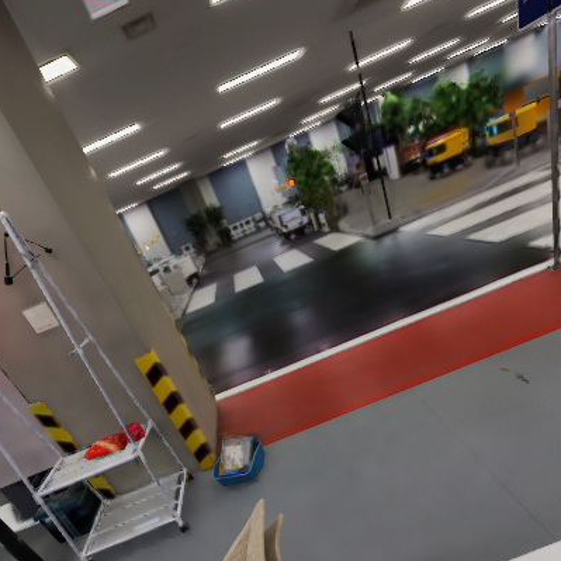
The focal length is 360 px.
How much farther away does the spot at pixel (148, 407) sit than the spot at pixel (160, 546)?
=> 0.37 m behind.
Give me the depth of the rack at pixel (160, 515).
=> It's roughly 1.56 m from the lens.
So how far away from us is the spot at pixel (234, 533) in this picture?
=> I'd say 1.39 m.
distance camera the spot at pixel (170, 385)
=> That's 1.85 m.
